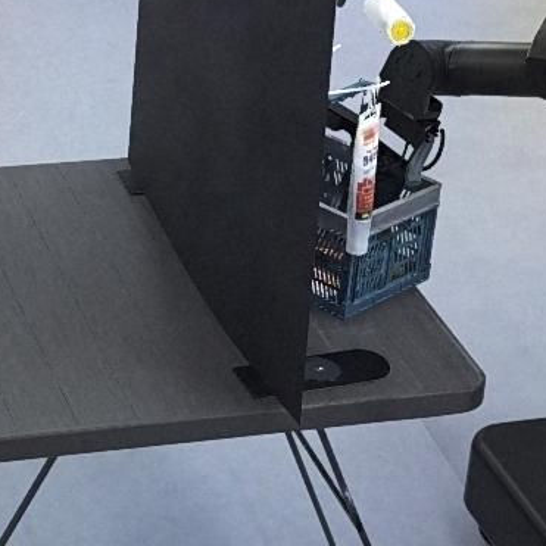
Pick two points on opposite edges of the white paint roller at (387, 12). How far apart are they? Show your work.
Physical size ~ 4.0 cm
Edges: (371, 21), (398, 7)
Size in pixels = sqrt((398 - 371)**2 + (21 - 7)**2) = 30 px
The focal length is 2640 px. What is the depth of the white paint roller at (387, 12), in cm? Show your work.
Depth = focal length * physical size / size in pixels = 2640 * 4.0 / 30 = 352.0 cm
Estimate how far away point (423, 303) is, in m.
3.77
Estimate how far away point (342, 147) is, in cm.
386.1
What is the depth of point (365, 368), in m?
3.58
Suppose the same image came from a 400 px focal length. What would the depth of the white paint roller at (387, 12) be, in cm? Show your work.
Depth = focal length * physical size / size in pixels = 400 * 4.0 / 30 = 53.3 cm
